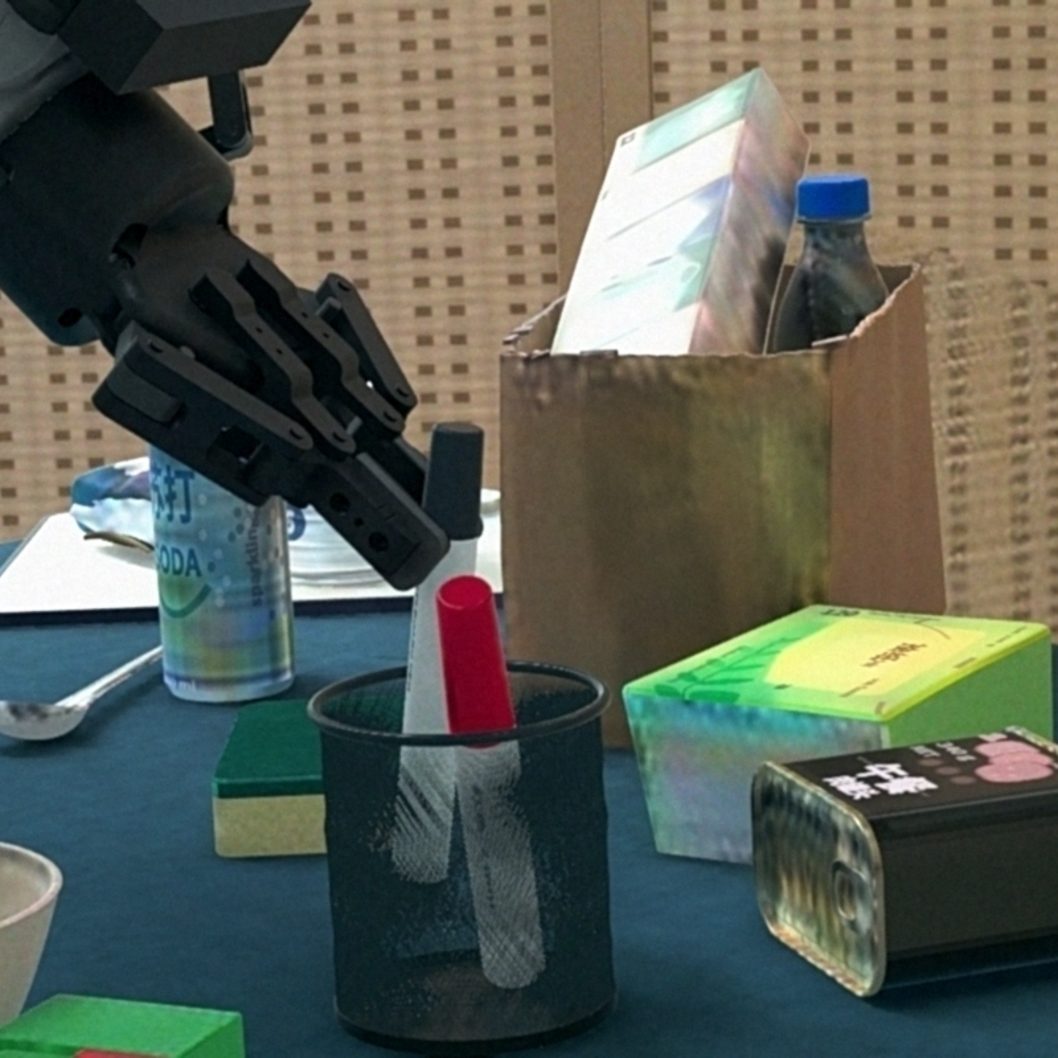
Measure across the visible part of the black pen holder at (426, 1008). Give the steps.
Actual size ~ 8.2 cm
Opposite edges: (328, 866), (608, 851)
Size in pixels = sqrt((608 - 328)**2 + (866 - 851)**2) = 280 px
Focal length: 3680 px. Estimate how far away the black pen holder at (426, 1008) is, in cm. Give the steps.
Depth = focal length * actual size / size in pixels = 3680 * 8.2 / 280 = 107.8 cm
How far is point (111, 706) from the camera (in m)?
1.49
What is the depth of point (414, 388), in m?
2.39
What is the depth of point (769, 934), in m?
1.16
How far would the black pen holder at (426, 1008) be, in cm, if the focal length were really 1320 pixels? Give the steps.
Depth = focal length * actual size / size in pixels = 1320 * 8.2 / 280 = 38.7 cm
